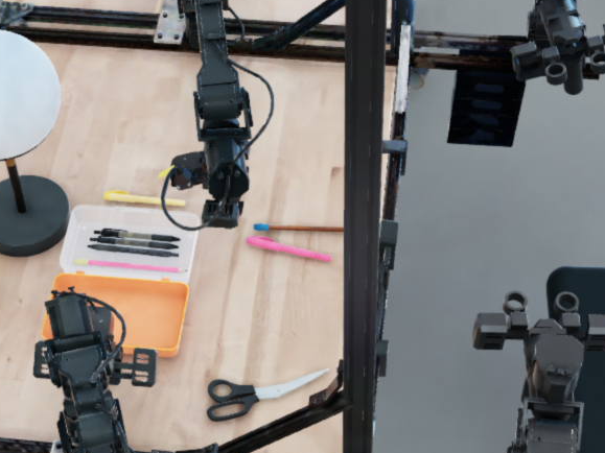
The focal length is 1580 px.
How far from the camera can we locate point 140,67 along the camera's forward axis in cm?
278.6

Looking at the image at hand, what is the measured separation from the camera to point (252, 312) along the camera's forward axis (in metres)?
2.44

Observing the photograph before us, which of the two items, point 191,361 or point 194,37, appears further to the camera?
point 194,37

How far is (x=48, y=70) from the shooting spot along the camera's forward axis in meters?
2.30

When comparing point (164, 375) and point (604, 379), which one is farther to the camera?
point (604, 379)

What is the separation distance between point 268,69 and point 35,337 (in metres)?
0.68

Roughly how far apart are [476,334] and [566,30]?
0.60m

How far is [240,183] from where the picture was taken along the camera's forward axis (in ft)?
7.53

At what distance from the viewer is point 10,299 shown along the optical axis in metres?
2.46

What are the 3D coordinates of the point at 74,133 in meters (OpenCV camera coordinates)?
(-0.391, -0.160, 2.688)

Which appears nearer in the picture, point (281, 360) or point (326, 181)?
point (281, 360)

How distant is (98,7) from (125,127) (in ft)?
1.03

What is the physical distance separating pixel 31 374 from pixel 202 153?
1.386 ft

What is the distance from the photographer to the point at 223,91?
2287mm

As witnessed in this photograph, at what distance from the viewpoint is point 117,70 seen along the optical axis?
2.78 metres

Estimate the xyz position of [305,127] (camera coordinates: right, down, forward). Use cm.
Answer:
(0.5, -16.8, 268.7)

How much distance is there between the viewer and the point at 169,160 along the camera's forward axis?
2.65 m
